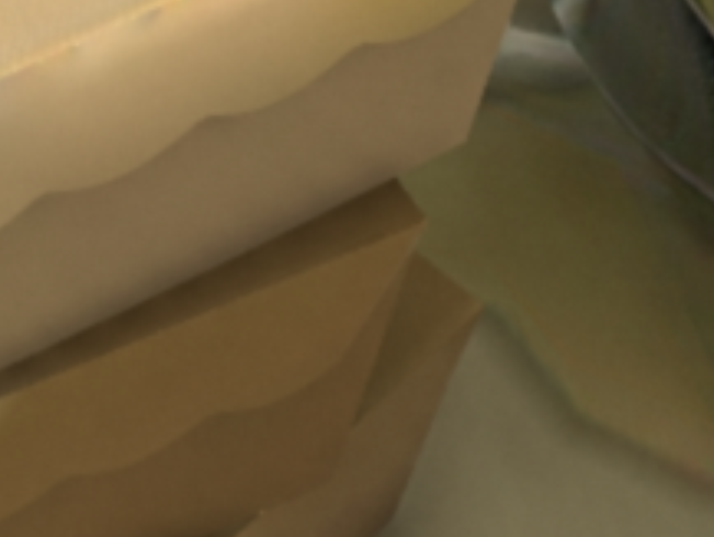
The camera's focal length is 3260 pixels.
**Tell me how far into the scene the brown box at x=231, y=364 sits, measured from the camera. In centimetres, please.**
47.5 centimetres

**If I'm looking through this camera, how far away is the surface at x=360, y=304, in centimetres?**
48.5 centimetres

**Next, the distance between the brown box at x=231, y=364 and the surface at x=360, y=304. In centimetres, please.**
2.3 centimetres

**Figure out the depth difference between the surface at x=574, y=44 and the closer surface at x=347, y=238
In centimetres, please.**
20.7 centimetres

